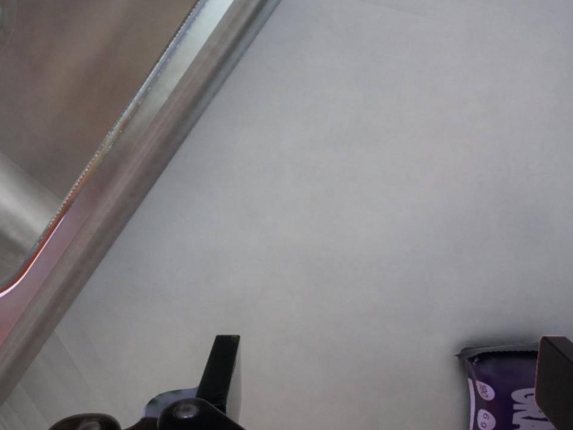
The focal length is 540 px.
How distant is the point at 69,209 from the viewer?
0.292 meters

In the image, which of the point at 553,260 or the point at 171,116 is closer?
the point at 553,260

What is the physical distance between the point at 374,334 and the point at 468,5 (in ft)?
0.543

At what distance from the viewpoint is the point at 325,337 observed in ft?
0.904

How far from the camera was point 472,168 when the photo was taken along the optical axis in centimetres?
26.0

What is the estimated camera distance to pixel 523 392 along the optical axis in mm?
248

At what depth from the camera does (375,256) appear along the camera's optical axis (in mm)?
269

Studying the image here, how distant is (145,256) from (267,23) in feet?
0.446

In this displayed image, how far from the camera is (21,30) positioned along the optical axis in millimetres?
413

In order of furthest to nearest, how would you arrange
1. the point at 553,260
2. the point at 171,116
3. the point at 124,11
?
the point at 124,11, the point at 171,116, the point at 553,260

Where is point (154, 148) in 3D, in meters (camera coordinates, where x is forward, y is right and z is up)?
(0.282, -0.069, 0.035)

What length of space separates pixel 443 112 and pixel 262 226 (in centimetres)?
10.6

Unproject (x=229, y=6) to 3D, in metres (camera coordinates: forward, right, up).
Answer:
(0.273, -0.029, 0.105)

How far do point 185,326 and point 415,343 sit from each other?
120 mm

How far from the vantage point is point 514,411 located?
249 millimetres

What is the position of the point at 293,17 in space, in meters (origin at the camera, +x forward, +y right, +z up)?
(0.270, 0.004, 0.099)

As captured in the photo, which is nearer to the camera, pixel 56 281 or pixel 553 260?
pixel 553 260

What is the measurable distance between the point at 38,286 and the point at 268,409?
0.142 metres

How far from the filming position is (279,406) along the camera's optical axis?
281 millimetres

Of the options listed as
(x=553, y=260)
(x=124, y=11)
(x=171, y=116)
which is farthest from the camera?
(x=124, y=11)

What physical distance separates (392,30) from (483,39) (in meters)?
0.043

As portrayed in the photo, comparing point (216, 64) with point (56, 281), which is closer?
point (216, 64)

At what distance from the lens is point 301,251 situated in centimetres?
27.5
